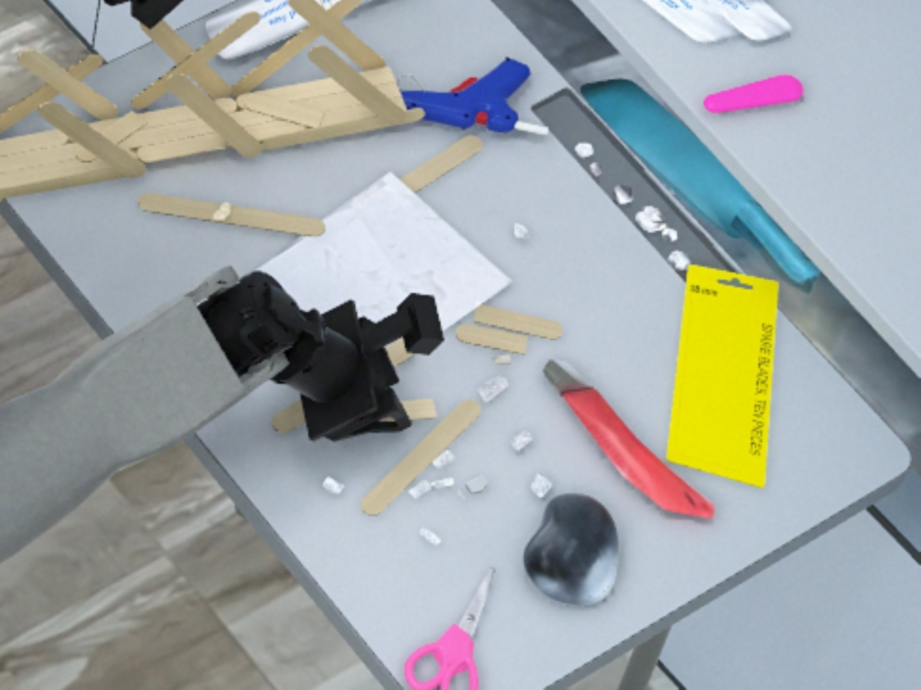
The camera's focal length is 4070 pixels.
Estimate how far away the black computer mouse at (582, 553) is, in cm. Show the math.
Physical span ≈ 7.3 cm
Opposite edges: (537, 531), (616, 570)
Span in pixels = √((616 - 537)² + (570 - 531)²) = 88 px
Depth = focal length × physical span / span in pixels = 4070 × 7.3 / 88 = 337.6 cm
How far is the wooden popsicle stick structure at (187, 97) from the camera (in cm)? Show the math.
Physical span ≈ 11.1 cm
Opposite edges: (175, 32), (198, 152)
Span in pixels = √((198 - 175)² + (152 - 32)²) = 122 px
Depth = focal length × physical span / span in pixels = 4070 × 11.1 / 122 = 370.3 cm
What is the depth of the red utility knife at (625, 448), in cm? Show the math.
Physical span ≈ 18.1 cm
Opposite edges: (544, 368), (694, 516)
Span in pixels = √((694 - 544)² + (516 - 368)²) = 211 px
Depth = focal length × physical span / span in pixels = 4070 × 18.1 / 211 = 349.1 cm
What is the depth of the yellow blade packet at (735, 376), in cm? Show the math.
Physical span ≈ 8.2 cm
Opposite edges: (676, 370), (771, 381)
Span in pixels = √((771 - 676)² + (381 - 370)²) = 96 px
Depth = focal length × physical span / span in pixels = 4070 × 8.2 / 96 = 347.6 cm
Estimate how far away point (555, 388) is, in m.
3.43
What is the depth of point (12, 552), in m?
3.10
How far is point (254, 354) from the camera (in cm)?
321.2
